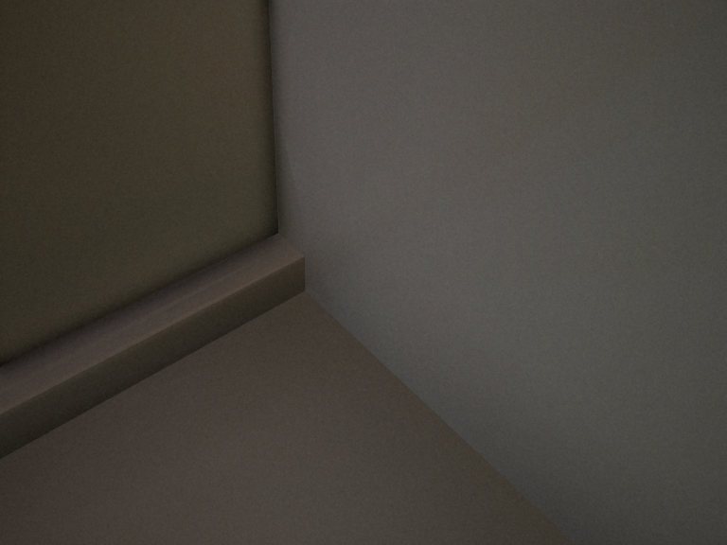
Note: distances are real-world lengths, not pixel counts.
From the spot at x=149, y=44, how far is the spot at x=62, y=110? 1.2 in
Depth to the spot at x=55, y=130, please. 6.6 in
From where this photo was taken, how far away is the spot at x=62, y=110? 6.6 in
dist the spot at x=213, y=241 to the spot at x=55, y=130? 2.9 in
